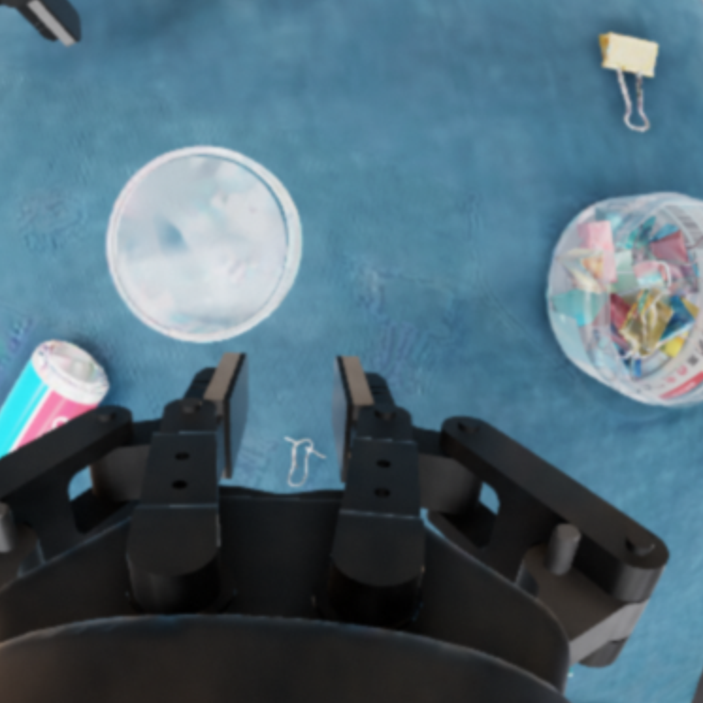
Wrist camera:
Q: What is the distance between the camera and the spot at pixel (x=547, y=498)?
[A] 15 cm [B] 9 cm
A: B
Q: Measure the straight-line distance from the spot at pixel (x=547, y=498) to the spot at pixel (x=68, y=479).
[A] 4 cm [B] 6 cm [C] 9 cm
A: C
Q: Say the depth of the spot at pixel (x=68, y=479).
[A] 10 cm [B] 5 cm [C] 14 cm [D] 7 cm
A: A
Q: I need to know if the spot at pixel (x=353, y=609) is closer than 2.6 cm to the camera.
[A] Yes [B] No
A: B
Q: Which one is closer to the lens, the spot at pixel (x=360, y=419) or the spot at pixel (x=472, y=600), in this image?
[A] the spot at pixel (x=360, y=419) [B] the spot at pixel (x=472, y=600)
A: B
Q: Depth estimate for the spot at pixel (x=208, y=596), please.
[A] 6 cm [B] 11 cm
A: A
